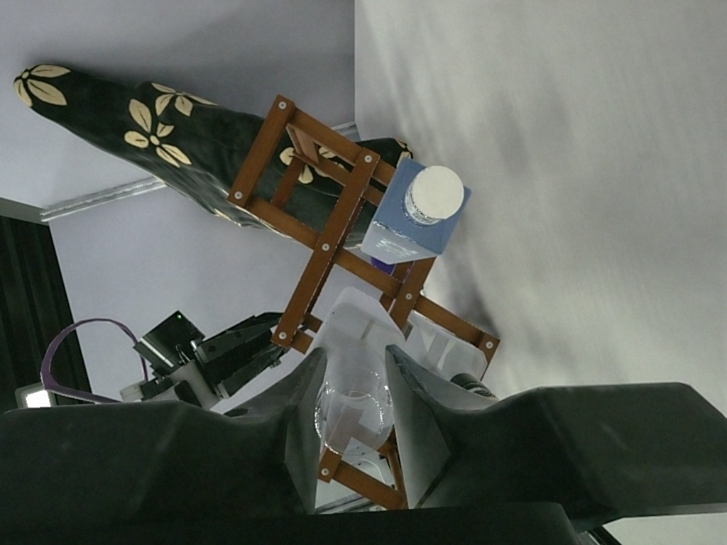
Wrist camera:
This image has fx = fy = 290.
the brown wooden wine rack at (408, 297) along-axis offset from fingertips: 12.8 cm
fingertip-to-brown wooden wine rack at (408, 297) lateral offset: right 6.0 cm
